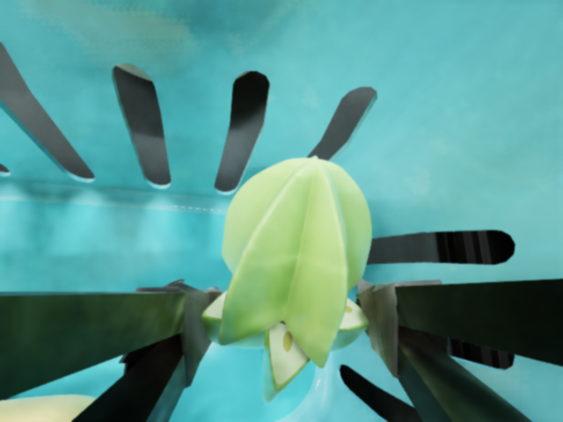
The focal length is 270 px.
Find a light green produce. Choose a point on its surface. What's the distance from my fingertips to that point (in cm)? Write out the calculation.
Where the fingertips would meet: at (288, 294), depth ≈ 9.7 cm
Light green produce: at (303, 219), depth ≈ 5.9 cm
Ahead = object depth - fingertip depth = 5.9 - 9.7 = -3.8 cm
Right of the fingertips ≈ 0.2 cm
Down from the fingertips ≈ -2.8 cm
Straight-line distance = √(ahead² + right² + down²) = √((-3.8)² + 0.2² + (-2.8)²) = 4.7 cm
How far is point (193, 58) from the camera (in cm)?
6.6
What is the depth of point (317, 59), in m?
0.067
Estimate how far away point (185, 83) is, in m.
0.073
